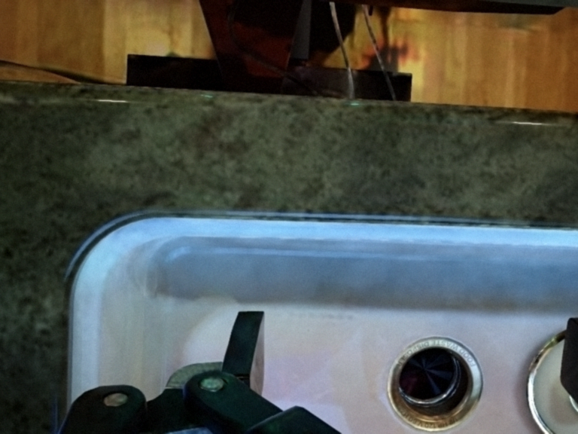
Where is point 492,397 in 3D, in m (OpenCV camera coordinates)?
(0.246, 0.218, 0.657)

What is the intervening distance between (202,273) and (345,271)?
6.49 inches

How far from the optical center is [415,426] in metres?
0.66

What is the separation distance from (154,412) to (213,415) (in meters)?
0.02

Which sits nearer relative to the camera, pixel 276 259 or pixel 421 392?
pixel 276 259

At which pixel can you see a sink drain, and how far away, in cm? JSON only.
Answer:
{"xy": [436, 397], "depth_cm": 70.3}

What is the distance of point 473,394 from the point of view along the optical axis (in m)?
0.66

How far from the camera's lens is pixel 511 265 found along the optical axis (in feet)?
2.10

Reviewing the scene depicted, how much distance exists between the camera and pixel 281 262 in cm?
62.4

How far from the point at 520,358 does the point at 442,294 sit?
0.411ft

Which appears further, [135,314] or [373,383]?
[373,383]

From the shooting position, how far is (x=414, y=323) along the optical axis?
64.7 cm

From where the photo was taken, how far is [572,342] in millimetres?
151

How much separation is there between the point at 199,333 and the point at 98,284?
0.21 m

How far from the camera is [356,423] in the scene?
64.7 cm

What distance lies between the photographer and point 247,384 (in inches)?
4.70

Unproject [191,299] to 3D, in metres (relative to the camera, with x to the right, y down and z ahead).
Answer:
(-0.111, 0.094, 0.619)

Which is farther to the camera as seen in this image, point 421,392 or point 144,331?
point 421,392
